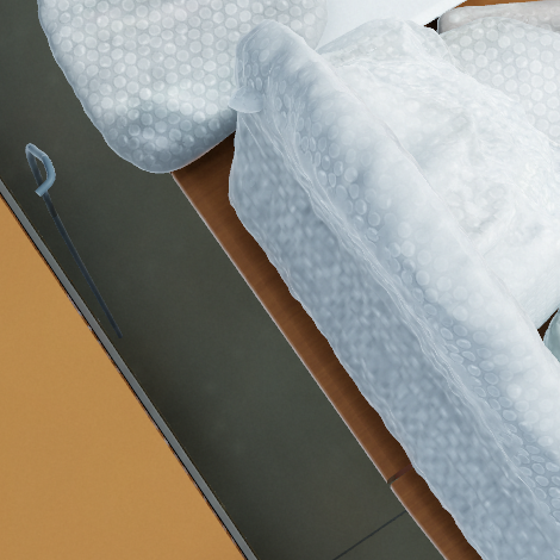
Estimate how far from the lens the spot at pixel column 497, row 530 is. Use metres. No need to be exact.
Answer:
~1.3 m.
What's the depth of the spot at pixel column 524, row 169 in this frame? Use metres. No need to be exact.
Answer:
~1.3 m.
Depth estimate for the spot at pixel column 155, row 89, please. Use metres. No need to be exact.
Answer:
~1.4 m.
What depth would a depth sensor at the camera report for the spot at pixel column 197, row 349? Use metres. No need to be exact.
Answer:
~2.2 m.
How far does the spot at pixel column 532, row 207 lie from the point of view of this shot? Use metres. No need to be exact.
Answer:
~1.2 m.
